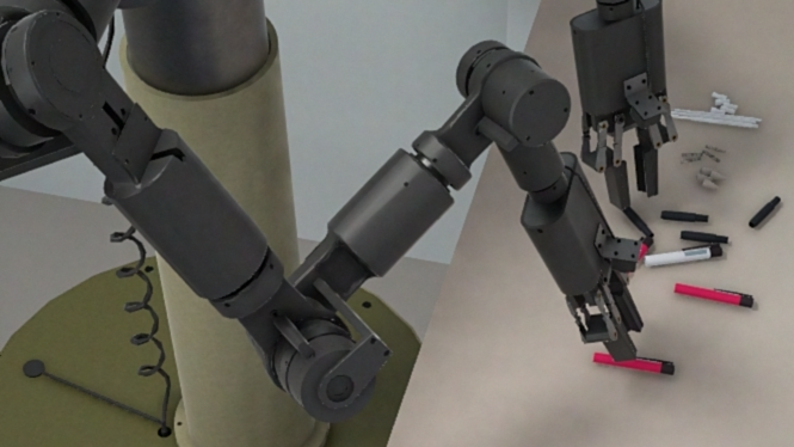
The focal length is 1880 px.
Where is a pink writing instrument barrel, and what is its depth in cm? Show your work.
Position in the image: (654, 368)
Endpoints: (593, 355), (674, 369)
Size in the image = sqrt((674 - 593)^2 + (369 - 355)^2) = 82 px
True size: about 8.2 cm
Distance from the camera = focal length * true size / size in the image = 1880 * 8.2 / 82 = 188.0 cm
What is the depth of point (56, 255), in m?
2.991
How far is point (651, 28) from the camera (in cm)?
186.1
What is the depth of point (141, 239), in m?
3.012
